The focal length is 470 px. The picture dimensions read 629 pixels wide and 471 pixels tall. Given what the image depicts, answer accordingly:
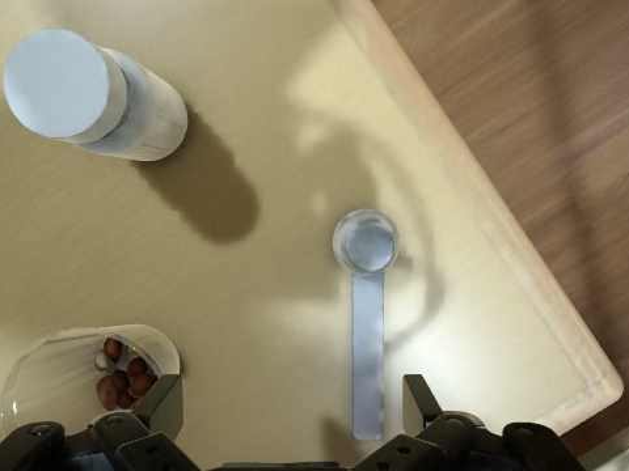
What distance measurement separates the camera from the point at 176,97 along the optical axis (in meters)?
0.267

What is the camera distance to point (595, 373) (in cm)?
29.4

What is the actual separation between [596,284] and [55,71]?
115.6cm

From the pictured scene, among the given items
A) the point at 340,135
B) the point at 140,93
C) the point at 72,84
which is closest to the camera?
the point at 72,84

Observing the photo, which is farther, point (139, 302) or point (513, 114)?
point (513, 114)

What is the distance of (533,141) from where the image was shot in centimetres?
103.3

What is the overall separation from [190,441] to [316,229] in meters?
0.161

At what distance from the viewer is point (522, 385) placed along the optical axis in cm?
29.6

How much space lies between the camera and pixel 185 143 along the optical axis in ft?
0.942

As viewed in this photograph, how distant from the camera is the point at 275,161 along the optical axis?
28.7 cm

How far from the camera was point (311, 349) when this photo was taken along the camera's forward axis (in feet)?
0.975

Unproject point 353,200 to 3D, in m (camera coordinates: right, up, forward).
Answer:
(0.024, 0.021, 0.288)

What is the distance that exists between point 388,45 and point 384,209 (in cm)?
9.8

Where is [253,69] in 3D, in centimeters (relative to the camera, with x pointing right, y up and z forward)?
(-3.7, 10.0, 28.2)

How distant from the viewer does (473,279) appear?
29.0 centimetres

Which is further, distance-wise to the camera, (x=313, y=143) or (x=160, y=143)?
(x=313, y=143)

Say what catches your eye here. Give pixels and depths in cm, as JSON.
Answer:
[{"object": "nuts", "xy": [110, 390], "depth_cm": 29.1}, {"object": "white cylinder", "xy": [74, 90], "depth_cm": 19.0}, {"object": "grey measuring scoop", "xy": [374, 237], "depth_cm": 25.8}]

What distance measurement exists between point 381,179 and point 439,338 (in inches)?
4.16
